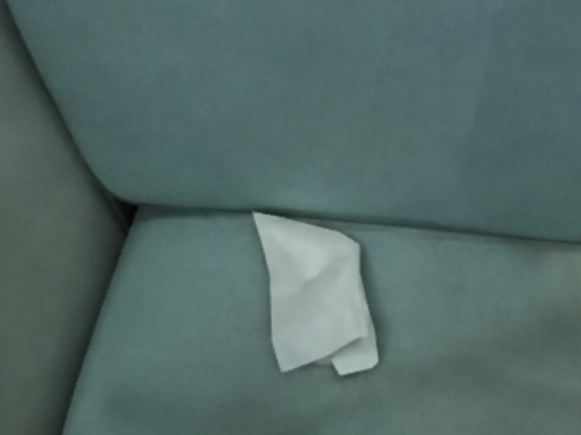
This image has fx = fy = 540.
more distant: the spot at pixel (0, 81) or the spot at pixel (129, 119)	The spot at pixel (129, 119).
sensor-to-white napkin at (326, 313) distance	496 millimeters.
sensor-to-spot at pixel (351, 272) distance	539 millimeters.
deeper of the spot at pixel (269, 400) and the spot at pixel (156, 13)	The spot at pixel (269, 400).
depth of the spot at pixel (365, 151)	488 millimeters.
